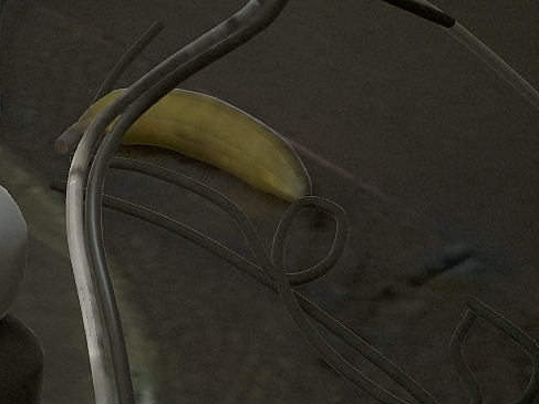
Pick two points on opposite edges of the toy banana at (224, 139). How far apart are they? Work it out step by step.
True size ~ 4.0 cm
Edges: (216, 165), (236, 107)
Apparent size = sqrt((236 - 216)**2 + (165 - 107)**2) = 61 px
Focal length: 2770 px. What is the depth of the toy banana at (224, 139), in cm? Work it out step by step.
Distance = focal length * true size / apparent size = 2770 * 4.0 / 61 = 181.6 cm
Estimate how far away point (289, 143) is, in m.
1.774
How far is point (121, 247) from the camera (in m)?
1.710
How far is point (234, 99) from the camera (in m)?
1.883
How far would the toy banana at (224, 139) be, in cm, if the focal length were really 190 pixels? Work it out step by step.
Distance = focal length * true size / apparent size = 190 * 4.0 / 61 = 12.5 cm
